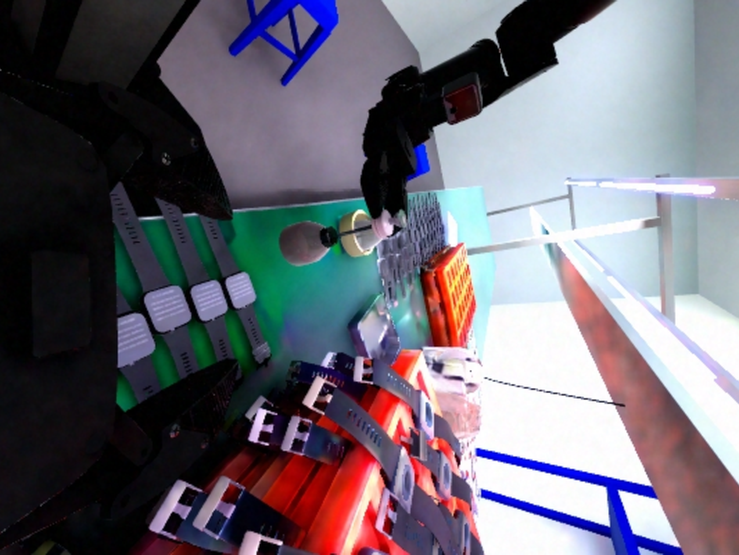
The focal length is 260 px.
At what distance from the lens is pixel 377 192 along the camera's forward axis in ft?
1.051

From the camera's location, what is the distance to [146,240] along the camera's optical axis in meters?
0.234

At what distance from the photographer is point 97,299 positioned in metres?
0.057

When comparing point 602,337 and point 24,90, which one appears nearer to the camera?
point 24,90

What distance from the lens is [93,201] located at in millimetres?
57

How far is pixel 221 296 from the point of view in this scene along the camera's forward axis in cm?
28.7

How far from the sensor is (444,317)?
0.970m

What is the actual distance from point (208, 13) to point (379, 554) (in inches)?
73.01

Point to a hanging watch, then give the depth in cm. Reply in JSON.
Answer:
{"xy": [316, 439], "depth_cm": 18.9}

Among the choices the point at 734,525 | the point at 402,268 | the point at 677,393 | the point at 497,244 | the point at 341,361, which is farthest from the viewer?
the point at 497,244

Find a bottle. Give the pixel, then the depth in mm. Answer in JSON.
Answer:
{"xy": [305, 243], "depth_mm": 373}

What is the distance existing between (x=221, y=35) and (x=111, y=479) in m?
1.763

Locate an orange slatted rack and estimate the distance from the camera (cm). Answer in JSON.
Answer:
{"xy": [454, 280], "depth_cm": 103.4}

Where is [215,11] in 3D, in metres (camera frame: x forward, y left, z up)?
(1.172, 0.736, 1.254)

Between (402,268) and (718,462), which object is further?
(402,268)

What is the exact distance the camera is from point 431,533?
228 millimetres

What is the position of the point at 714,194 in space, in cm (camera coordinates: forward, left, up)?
(96.0, -107.8, 26.0)

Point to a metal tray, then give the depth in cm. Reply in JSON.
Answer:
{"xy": [376, 342], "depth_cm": 61.9}

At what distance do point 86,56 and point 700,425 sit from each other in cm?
108.8

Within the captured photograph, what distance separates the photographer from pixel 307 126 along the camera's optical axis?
168.8cm

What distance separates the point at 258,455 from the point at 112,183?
0.293m
